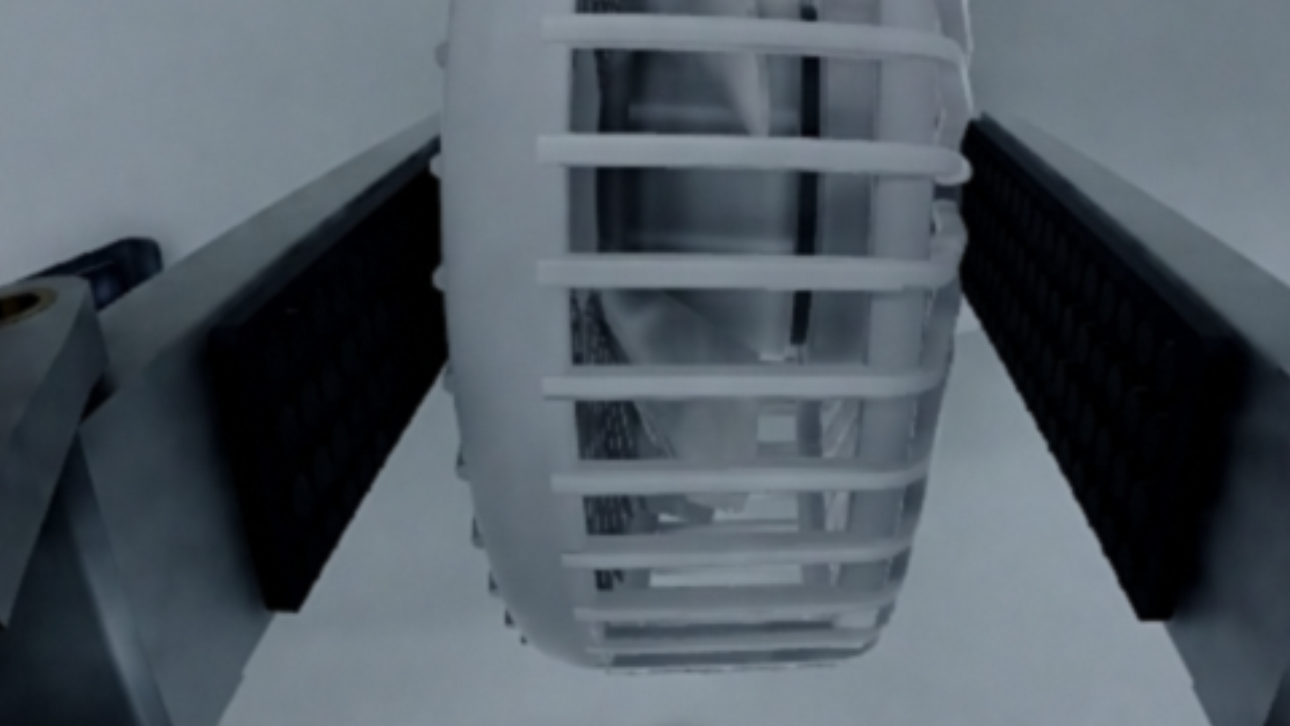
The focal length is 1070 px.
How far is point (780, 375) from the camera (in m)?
0.085
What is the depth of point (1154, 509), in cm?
6.4
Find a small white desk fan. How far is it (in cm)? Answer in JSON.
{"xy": [737, 165], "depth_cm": 7.9}
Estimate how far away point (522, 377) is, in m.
0.084
